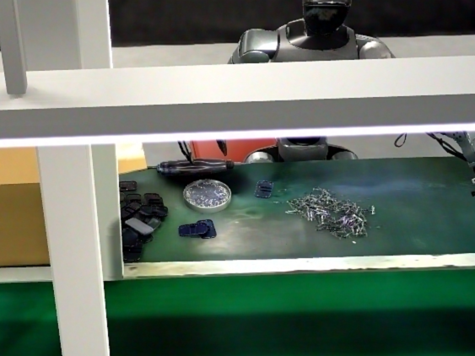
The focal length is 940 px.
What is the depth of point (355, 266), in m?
2.127
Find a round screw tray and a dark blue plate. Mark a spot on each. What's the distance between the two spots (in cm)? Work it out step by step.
Round screw tray: at (207, 208), depth ≈ 230.4 cm
Dark blue plate: at (202, 226), depth ≈ 225.5 cm
Offset across the image ≈ 4.4 cm
Depth offset = 230.4 − 225.5 = 4.9 cm
Total distance = √(offset across the image² + depth offset²) = √(4.4² + 4.9²) = 6.6 cm
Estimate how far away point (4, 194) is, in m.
2.060
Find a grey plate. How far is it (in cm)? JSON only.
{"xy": [134, 223], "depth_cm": 226.0}
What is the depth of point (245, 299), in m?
2.061
